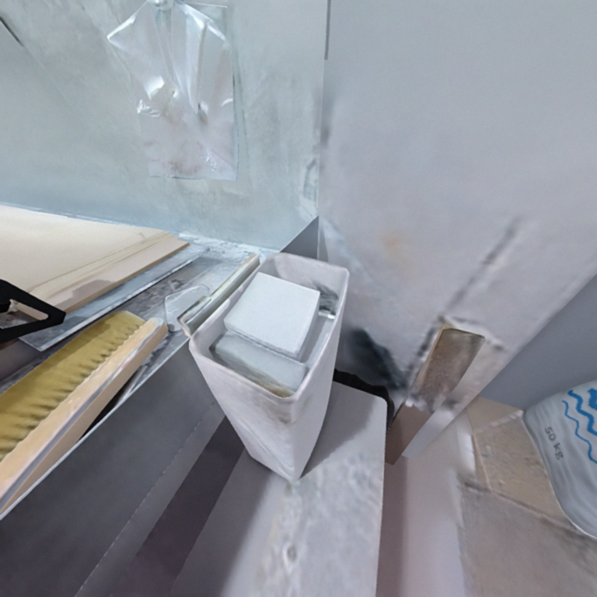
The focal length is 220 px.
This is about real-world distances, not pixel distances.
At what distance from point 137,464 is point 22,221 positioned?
738 mm

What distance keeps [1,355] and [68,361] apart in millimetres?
79

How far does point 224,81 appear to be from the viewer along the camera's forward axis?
329 mm

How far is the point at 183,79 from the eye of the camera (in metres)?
0.330

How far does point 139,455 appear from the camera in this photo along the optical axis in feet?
0.499

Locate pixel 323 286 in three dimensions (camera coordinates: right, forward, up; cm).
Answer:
(3.1, 26.2, 1.5)

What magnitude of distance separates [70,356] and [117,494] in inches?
7.06

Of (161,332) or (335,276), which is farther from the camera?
(161,332)

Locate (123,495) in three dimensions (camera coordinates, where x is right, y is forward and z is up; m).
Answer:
(-0.119, 0.147, -0.134)

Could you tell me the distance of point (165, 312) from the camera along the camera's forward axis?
0.329 metres

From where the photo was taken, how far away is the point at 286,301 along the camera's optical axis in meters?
0.211

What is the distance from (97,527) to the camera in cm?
13.5

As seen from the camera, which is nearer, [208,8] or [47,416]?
[47,416]

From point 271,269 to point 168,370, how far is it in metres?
0.147

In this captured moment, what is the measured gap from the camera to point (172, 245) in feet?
1.373

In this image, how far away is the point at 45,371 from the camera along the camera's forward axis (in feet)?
0.742

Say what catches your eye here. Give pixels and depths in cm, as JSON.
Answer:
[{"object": "long board", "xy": [95, 307], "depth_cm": 28.5}, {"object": "white plastic container", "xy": [280, 424], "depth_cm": 16.2}, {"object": "clear plastic bag", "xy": [164, 38], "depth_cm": 33.2}]

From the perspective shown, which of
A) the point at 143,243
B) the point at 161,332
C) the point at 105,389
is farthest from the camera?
the point at 143,243
